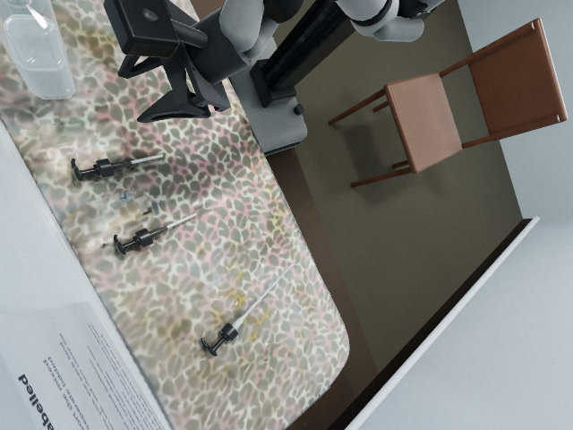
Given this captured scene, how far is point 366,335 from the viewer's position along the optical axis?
1.62 meters

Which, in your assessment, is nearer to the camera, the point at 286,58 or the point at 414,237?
the point at 286,58

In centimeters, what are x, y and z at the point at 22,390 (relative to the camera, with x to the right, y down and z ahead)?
(-11.8, 7.8, 13.4)

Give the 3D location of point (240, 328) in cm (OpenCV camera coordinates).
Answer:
(-9.1, 22.3, 59.1)

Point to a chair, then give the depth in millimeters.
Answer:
(502, 87), 1266 millimeters

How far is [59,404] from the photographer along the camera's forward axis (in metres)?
0.16

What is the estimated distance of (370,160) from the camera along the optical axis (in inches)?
69.23

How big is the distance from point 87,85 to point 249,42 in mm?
386

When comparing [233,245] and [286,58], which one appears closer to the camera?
[233,245]

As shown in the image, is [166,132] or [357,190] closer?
[166,132]

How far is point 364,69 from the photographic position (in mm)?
1809

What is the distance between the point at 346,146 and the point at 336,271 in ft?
2.27

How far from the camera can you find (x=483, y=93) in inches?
52.44

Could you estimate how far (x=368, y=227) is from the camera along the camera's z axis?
1.70 m

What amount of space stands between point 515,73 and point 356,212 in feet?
2.94

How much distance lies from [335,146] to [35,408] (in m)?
1.62

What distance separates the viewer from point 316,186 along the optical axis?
5.085 feet

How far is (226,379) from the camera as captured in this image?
1.860ft
